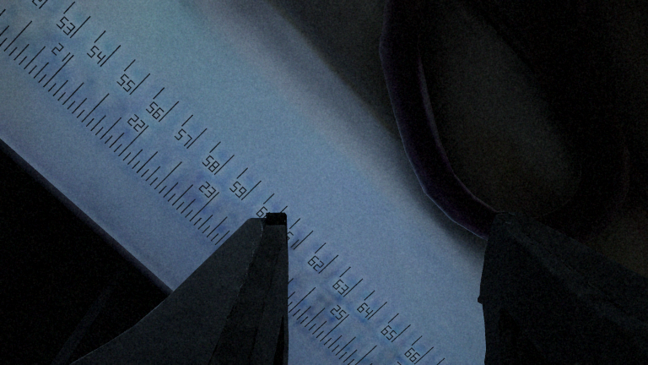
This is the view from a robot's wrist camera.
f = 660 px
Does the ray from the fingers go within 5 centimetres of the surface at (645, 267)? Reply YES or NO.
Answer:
NO
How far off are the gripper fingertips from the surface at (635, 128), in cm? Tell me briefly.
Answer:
The gap is 13 centimetres.
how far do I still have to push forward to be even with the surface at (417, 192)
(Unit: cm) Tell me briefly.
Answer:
8 centimetres along the approach axis.
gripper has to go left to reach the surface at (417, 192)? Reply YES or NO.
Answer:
NO
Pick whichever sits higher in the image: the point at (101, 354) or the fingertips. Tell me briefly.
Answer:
In the image, the fingertips appear higher than the point at (101, 354).
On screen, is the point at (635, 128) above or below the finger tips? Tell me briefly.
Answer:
In the frame, the point at (635, 128) is above the finger tips.
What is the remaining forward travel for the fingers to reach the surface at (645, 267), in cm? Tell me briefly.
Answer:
Approximately 8 centimetres.
